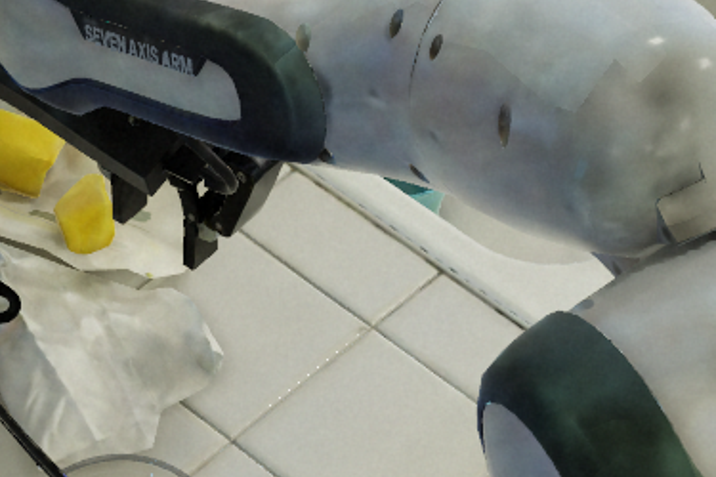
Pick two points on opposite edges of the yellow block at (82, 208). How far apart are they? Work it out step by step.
True size: about 4.0 cm
Opposite edges: (75, 183), (95, 251)
Apparent size = sqrt((95 - 75)^2 + (251 - 183)^2) = 71 px
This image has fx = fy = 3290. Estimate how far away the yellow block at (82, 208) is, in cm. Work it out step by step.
Distance from the camera = focal length * true size / apparent size = 3290 * 4.0 / 71 = 185.4 cm
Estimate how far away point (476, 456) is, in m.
1.742
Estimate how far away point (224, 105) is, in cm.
130.8
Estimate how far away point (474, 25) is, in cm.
120.3
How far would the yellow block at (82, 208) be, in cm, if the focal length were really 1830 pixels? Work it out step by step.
Distance from the camera = focal length * true size / apparent size = 1830 * 4.0 / 71 = 103.1 cm
